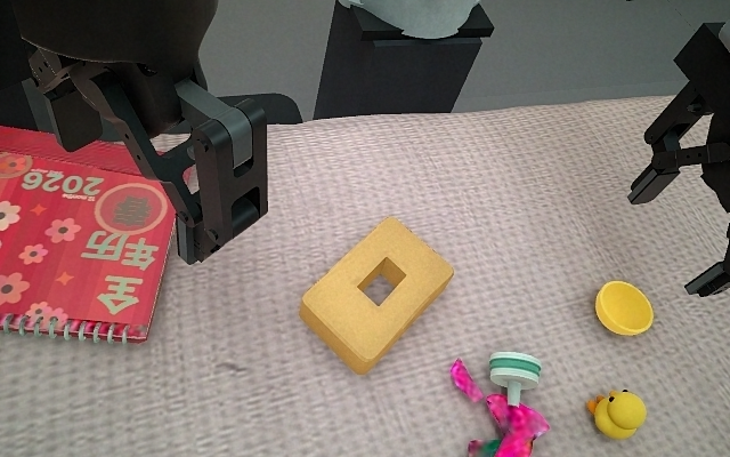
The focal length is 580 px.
(1) Let me check the distance from the colourful feather shuttlecock near (522, 432) to the yellow chick toy near (623, 423). (Unit: cm)
Solution: 7.4 centimeters
(2) What depth does the camera see the colourful feather shuttlecock near (522, 432) at in cm?
Solution: 41.5 centimeters
(3) Please identify which of the yellow bowl near (631, 303) and point (22, 53) is nearest the camera.
Solution: point (22, 53)
(4) At what distance from the camera does the yellow chick toy near (623, 423) appear in cm?
Solution: 42.1 centimeters
